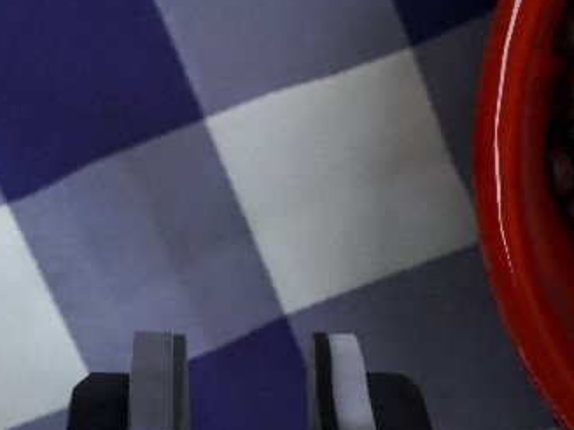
Prompt: At what distance from the camera does the surface at (142, 130) appear in centimeters?
Response: 30.5

Prompt: What's the camera depth reading for the surface at (65, 374) in centimeters?
Response: 31.9

Prompt: Is the surface at (335, 140) less than 40cm away from where the picture was taken?
Response: yes

Prompt: Find the depth of the surface at (175, 215). (in centimeters)
Response: 31.1

Prompt: How far from the camera would you say the surface at (398, 117) is in centimeters?
Response: 30.8

Prompt: camera to the surface at (25, 352) distance pls
(in centimeters)
Response: 31.7

Prompt: Tell me the distance from the viewpoint to the surface at (478, 7). (in centimeters)
Response: 30.3

Prompt: how far the surface at (142, 130) from the surface at (175, 215)
(in centimeters)
Response: 1.8

